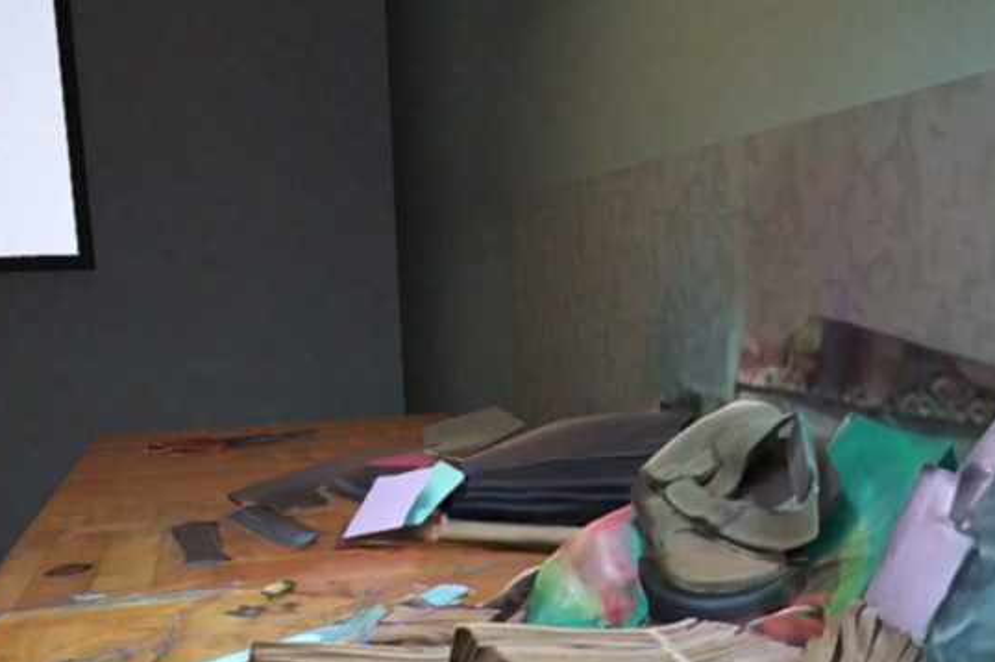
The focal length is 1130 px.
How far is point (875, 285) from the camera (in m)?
0.873
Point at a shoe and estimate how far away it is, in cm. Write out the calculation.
Position in the image: (762, 500)
Edge pixels: (699, 526), (810, 431)
Size in pixels = sqrt((810 - 699)**2 + (526 - 431)**2) = 146 px
Physical size ~ 9.2 cm
Depth = focal length * physical size / size in pixels = 1130 * 9.2 / 146 = 71.2 cm
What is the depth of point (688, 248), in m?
1.209
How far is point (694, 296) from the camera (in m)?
1.205
